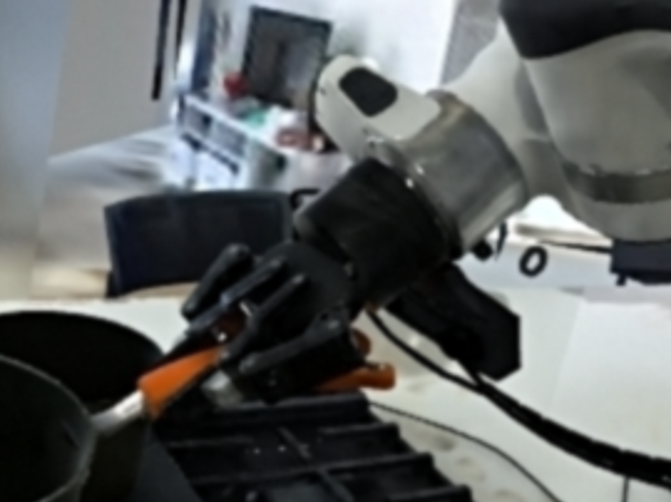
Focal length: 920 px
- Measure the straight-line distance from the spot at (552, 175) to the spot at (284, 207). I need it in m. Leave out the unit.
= 1.013
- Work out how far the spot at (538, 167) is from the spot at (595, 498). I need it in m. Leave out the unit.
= 0.541
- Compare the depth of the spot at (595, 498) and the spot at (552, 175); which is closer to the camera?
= spot at (552, 175)
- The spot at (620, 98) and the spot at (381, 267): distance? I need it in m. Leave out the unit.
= 0.145
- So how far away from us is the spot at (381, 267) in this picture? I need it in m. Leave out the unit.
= 0.492
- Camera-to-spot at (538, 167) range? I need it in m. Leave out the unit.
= 0.511
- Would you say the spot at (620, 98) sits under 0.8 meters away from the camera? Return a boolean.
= True
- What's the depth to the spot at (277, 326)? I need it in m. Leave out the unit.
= 0.490
